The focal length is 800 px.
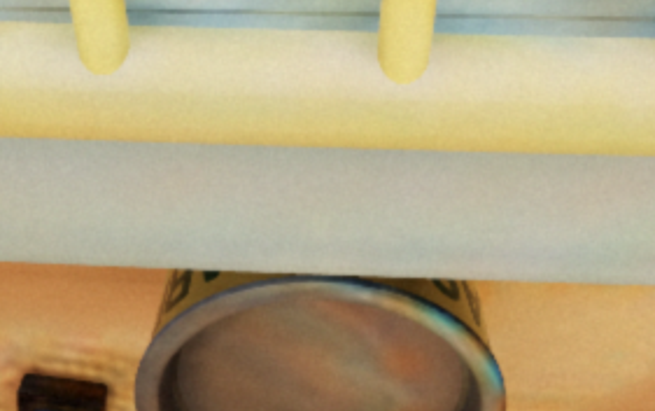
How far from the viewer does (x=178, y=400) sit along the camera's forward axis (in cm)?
15.4

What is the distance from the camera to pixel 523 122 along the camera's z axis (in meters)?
0.068

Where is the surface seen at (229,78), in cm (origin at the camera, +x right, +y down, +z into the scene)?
(-0.8, -1.0, 6.6)

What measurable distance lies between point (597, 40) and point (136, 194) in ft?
0.151

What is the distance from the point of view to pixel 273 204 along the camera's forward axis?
0.272 feet

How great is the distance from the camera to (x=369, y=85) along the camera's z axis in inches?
2.59

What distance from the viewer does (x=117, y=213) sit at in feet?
0.275

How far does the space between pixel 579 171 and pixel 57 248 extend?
5.5 cm

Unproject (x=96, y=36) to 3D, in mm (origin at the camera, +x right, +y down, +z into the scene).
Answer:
(-18, -13, 63)

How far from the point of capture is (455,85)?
6.6 centimetres

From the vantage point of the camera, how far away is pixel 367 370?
5.82 inches

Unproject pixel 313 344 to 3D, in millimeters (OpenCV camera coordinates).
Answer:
(-3, 25, 144)

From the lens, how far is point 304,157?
3.12 inches

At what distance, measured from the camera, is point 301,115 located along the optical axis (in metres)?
0.067

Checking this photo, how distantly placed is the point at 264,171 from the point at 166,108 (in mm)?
16

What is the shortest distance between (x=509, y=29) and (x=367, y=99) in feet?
0.055
